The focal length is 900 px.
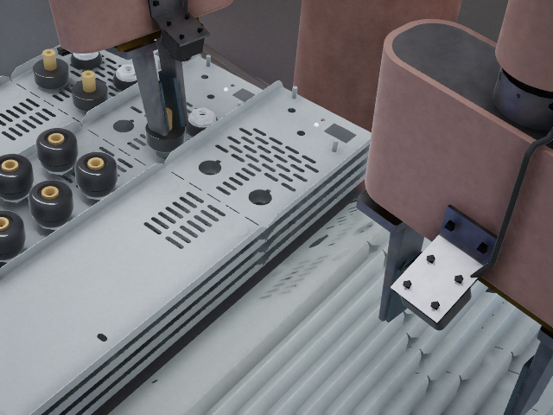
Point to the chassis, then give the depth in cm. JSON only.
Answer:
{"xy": [308, 386], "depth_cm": 53.3}

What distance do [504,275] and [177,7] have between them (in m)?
0.360

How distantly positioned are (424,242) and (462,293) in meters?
0.234

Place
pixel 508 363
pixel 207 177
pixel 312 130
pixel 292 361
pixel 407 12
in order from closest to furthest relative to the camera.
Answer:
pixel 292 361 → pixel 508 363 → pixel 207 177 → pixel 312 130 → pixel 407 12

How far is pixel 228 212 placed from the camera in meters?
0.666

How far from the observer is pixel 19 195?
0.681 metres

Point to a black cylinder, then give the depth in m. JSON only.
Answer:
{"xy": [64, 151], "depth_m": 0.697}

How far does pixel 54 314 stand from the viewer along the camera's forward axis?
58.3cm

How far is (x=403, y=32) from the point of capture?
406mm

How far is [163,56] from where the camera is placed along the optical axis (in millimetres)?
703

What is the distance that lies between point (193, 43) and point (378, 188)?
0.854 feet

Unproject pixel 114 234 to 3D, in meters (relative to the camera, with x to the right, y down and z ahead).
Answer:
(-0.115, 0.019, 0.640)

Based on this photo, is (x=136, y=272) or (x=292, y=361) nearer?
(x=292, y=361)

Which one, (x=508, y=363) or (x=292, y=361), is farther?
(x=508, y=363)

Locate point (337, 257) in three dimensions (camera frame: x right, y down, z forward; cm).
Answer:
(4.1, 3.4, 61.0)

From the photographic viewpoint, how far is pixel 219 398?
0.517 metres

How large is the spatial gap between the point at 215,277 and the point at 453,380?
17.4 cm

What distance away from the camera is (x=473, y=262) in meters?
0.400

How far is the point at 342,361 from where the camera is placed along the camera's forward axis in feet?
1.817
